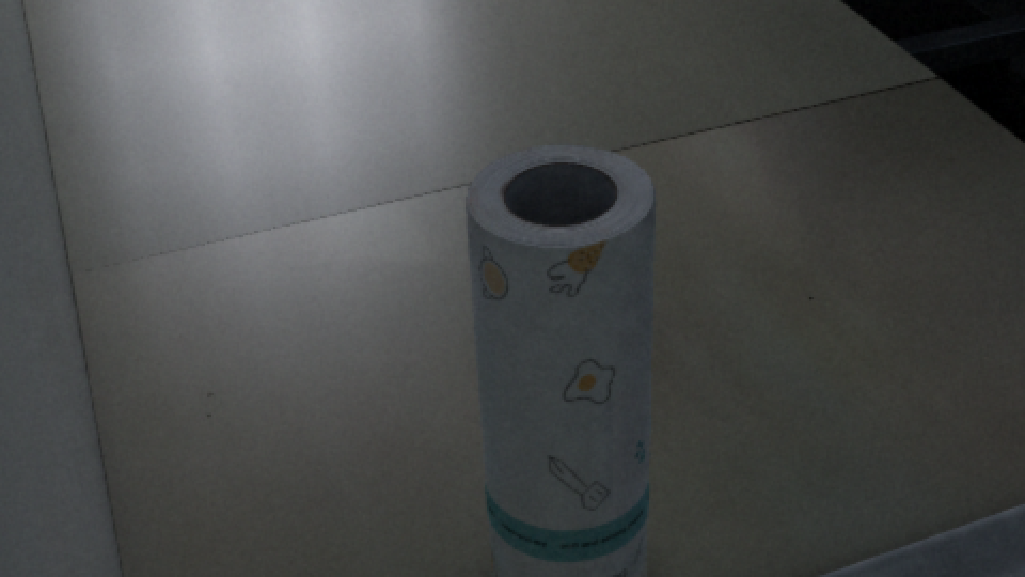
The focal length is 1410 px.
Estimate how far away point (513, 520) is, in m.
0.67
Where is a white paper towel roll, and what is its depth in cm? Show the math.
Position in the image: (556, 494)
Opposite edges: (478, 393), (651, 393)
Size in pixels = 651 - 478 = 173 px
Actual size ≈ 7.9 cm
Depth = focal length × actual size / size in pixels = 1410 × 7.9 / 173 = 64.4 cm
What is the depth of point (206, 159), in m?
1.09
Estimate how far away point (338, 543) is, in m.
0.77
